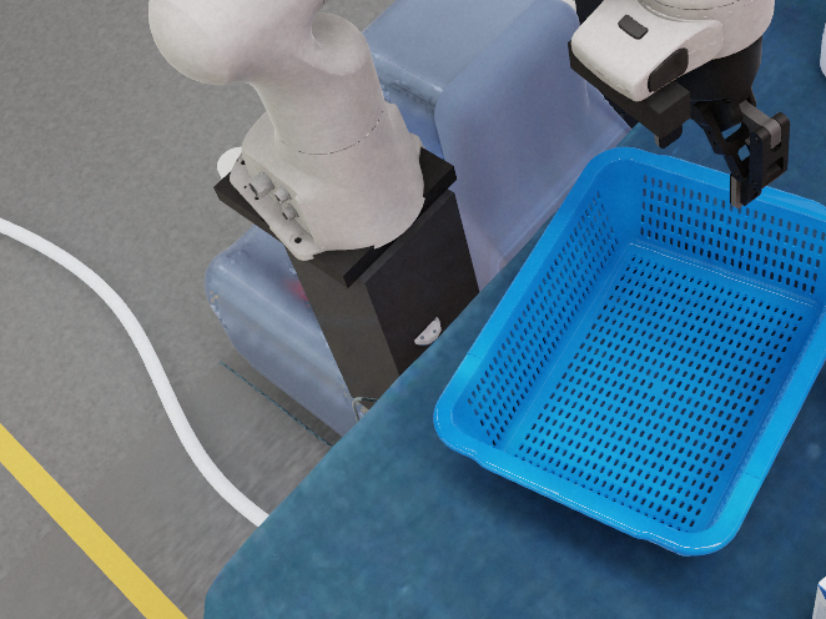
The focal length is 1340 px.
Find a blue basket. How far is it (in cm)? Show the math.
Position in the image: (623, 181)
Endpoints: (522, 267), (800, 409)
Size in pixels = sqrt((800 - 522)^2 + (409 - 267)^2) = 312 px
Actual size ≈ 26.8 cm
Depth = focal length * actual size / size in pixels = 1340 * 26.8 / 312 = 115.1 cm
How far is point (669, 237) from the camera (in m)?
1.283
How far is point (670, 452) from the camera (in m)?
1.188
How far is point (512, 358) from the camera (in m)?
1.204
